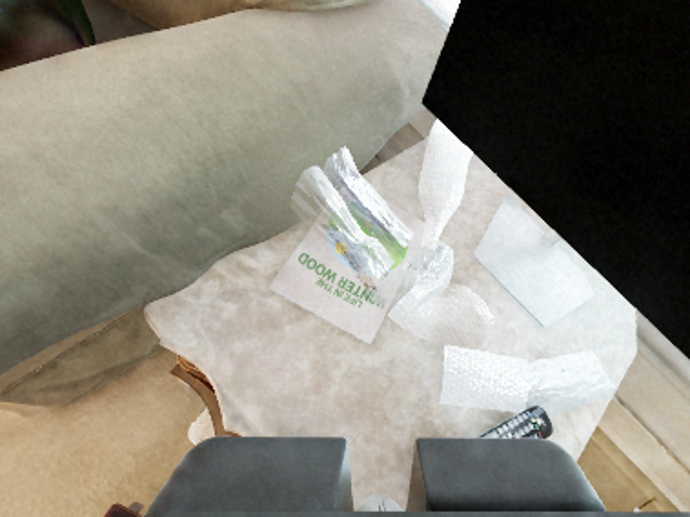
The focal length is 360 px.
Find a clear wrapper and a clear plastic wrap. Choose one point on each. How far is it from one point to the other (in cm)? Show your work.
Clear wrapper: at (345, 235), depth: about 47.3 cm
Clear plastic wrap: at (463, 374), depth: about 49.8 cm
Gap in the image plane: about 24.4 cm
Depth gap = 49.8 - 47.3 = 2.5 cm
Straight-line distance = sqrt(gap in the image plane^2 + depth gap^2) = sqrt(24.4^2 + 2.5^2) = 24.5 cm
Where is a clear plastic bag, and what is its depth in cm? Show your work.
Position in the image: (355, 192)
Opposite edges: (329, 157), (404, 250)
Apparent span = sqrt((404 - 329)^2 + (250 - 157)^2) = 119 px
Physical span: about 15.9 cm
Distance = focal length * physical span / apparent span = 360 * 15.9 / 119 = 48.1 cm
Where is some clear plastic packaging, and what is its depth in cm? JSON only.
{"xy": [401, 288], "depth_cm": 45.3}
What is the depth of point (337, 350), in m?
0.47
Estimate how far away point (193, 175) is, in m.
0.38
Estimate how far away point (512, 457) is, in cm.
4.4
